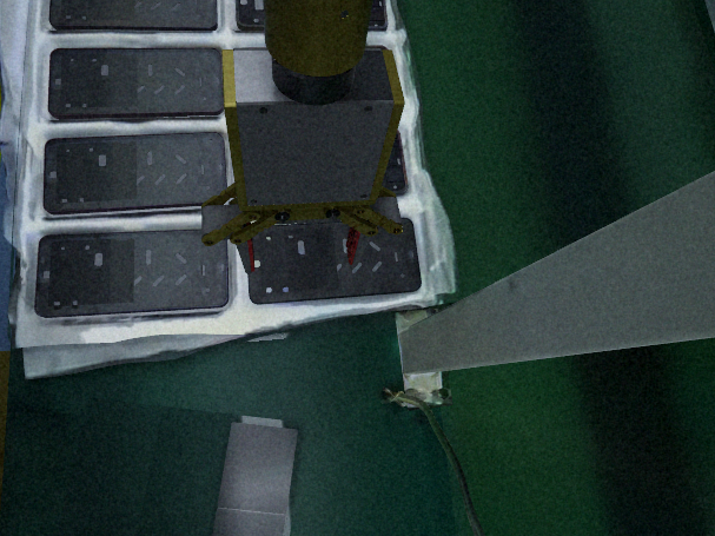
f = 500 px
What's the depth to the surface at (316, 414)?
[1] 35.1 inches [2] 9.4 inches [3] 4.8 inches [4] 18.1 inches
[4] 18.1 inches
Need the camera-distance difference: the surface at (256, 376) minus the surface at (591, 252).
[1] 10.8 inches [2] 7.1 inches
[1] 10.8 inches
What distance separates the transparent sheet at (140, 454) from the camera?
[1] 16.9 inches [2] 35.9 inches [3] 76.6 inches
[1] 16.9 inches
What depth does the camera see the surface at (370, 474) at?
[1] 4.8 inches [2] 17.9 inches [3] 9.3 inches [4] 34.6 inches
[2] 17.9 inches
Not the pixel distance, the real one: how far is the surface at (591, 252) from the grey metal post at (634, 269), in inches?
0.9 inches.
